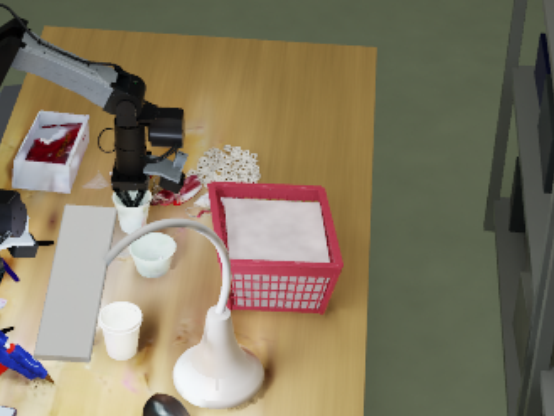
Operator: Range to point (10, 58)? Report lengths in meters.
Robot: 2.70
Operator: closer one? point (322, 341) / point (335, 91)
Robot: point (322, 341)
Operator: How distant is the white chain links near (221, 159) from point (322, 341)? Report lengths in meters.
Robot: 0.57
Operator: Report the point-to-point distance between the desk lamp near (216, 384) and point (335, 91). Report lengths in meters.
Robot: 0.98
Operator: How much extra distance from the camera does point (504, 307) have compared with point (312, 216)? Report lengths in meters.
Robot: 0.92
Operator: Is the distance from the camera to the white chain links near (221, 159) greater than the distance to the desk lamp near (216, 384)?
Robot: Yes
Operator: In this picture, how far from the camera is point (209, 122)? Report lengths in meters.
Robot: 3.26
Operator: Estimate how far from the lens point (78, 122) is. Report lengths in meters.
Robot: 3.16
